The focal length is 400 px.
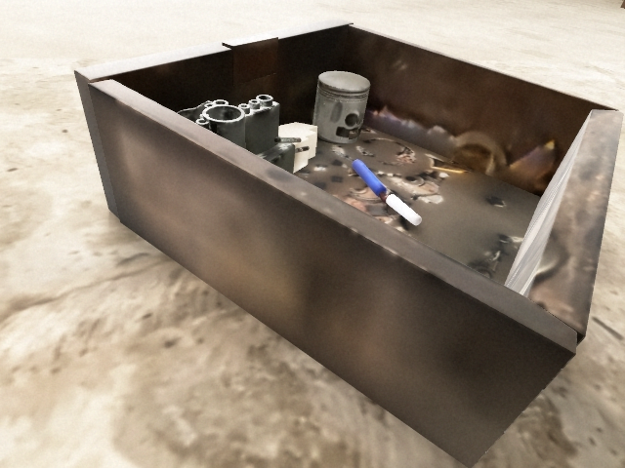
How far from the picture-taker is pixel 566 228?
17.8 cm

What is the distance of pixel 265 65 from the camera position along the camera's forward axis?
0.33 meters

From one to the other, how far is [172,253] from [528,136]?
0.31 metres

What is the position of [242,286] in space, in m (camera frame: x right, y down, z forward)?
(-0.040, 0.030, 0.228)

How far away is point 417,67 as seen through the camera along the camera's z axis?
38.3cm

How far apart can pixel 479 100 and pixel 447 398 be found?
0.946ft

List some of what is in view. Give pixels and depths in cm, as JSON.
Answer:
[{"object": "grey metal cylinder", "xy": [341, 107], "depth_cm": 37.8}, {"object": "blue white cylinder", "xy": [397, 207], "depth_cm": 30.8}, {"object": "brown open box", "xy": [419, 314], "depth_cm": 15.7}]

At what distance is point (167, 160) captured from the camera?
0.21m

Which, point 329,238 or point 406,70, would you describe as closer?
point 329,238

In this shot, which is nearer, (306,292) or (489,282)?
(489,282)

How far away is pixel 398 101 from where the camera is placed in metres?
0.41

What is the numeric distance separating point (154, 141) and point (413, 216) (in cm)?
18.4

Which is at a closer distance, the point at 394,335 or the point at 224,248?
the point at 394,335

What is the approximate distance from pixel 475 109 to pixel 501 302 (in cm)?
28.3

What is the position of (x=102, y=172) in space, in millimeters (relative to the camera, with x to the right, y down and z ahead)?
(-145, -43, 275)

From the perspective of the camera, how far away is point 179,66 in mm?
268

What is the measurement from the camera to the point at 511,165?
0.37 m

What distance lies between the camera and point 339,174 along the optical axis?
0.36 m
